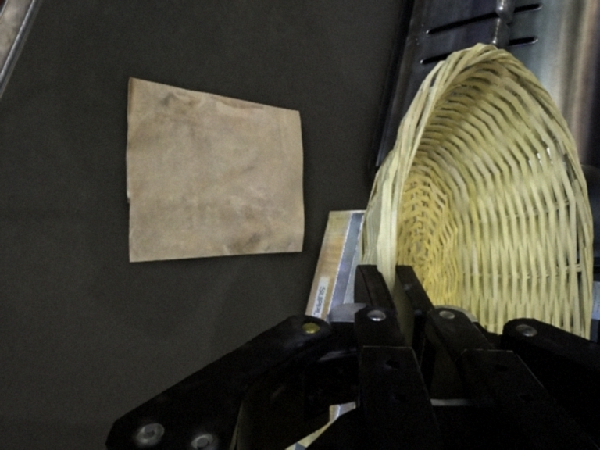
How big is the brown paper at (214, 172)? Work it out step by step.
Real size ≈ 12.8 cm
Edge pixels: (213, 94), (216, 256)
Size in the image = √((216 - 213)² + (256 - 94)²) = 162 px
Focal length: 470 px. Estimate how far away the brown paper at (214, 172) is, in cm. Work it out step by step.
Depth = focal length × real size / size in the image = 470 × 12.8 / 162 = 37.1 cm
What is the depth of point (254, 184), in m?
0.390
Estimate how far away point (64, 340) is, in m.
0.303
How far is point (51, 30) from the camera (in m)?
0.298
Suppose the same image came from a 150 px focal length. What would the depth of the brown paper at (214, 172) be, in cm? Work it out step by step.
Depth = focal length × real size / size in the image = 150 × 12.8 / 162 = 11.9 cm
